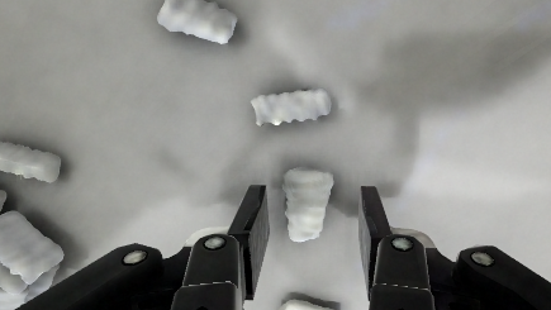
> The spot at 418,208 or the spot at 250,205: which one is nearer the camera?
the spot at 250,205
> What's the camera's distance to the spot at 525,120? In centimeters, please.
around 13.5 centimeters
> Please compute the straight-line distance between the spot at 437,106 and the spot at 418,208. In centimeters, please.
around 4.2 centimeters
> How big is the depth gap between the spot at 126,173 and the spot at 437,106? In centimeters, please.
around 2.2 centimeters
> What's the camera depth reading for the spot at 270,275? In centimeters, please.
around 16.9 centimeters
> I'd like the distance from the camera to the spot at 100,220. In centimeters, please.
around 16.8 centimeters
